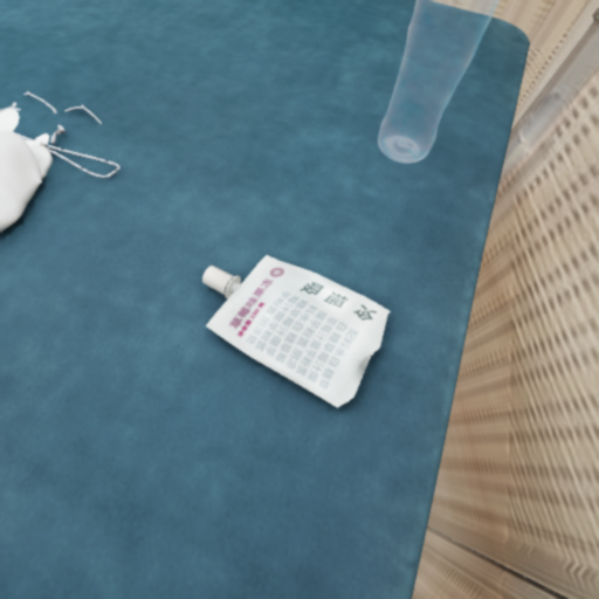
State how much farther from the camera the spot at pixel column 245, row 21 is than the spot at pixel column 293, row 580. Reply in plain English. Looks like 25.0 cm.
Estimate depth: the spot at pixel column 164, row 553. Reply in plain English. It's roughly 18.8 cm from the lens.
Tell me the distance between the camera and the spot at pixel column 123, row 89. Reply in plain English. The spot at pixel column 123, row 89 sits about 36.4 cm away.
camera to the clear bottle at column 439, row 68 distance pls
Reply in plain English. Around 25.1 cm.
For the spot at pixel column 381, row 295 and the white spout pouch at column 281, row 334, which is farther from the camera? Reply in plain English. The spot at pixel column 381, row 295 lies farther out.
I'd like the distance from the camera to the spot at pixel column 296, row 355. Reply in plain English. Depth: 22.3 cm.
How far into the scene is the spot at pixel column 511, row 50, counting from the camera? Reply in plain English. Around 43.8 cm.
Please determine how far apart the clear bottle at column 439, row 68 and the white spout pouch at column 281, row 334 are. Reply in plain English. Somewhere around 23.5 cm.
